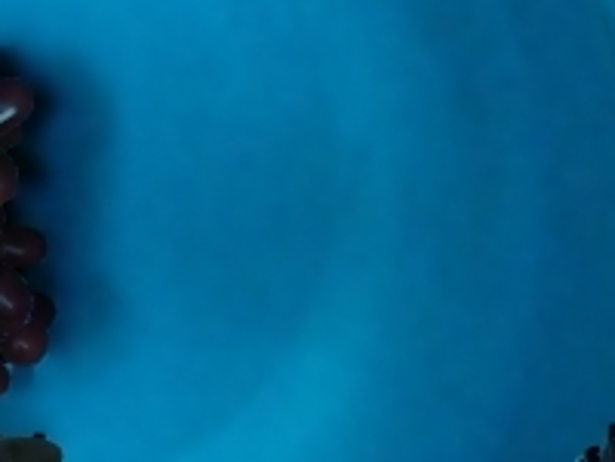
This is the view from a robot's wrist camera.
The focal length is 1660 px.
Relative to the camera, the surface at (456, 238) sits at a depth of 200 millimetres.
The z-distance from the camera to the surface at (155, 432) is 219 millimetres.
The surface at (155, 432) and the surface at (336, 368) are 26 millimetres apart.
